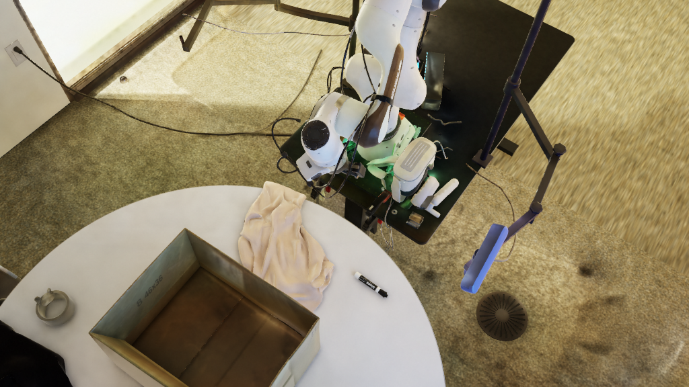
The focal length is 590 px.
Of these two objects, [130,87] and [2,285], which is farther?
[130,87]

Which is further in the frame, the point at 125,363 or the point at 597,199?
the point at 597,199

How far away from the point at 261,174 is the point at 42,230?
102.9 cm

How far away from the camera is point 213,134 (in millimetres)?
3009

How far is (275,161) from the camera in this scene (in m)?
2.95

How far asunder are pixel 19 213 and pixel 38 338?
4.059 feet

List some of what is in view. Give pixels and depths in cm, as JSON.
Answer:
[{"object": "controller", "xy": [424, 198], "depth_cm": 193.7}, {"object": "beige ring", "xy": [46, 296], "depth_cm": 175.4}, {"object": "cardboard box", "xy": [202, 291], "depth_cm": 181.7}, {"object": "headset", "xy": [406, 164], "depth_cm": 180.5}]

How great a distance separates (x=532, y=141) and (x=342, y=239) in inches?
60.70

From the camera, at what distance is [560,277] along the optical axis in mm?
2668

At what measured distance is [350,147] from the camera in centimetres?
204.9

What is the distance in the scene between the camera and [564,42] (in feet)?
7.85

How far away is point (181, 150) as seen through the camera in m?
2.97

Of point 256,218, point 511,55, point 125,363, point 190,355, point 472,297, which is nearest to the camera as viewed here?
point 125,363

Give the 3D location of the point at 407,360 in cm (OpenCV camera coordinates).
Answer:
(18.4, 49.0, 173.6)

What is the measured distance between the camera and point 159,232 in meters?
1.93

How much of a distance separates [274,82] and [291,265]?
1.59 metres

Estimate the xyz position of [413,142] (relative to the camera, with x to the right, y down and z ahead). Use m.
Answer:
(0.215, -0.161, 1.850)

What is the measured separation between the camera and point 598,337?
2.53 metres
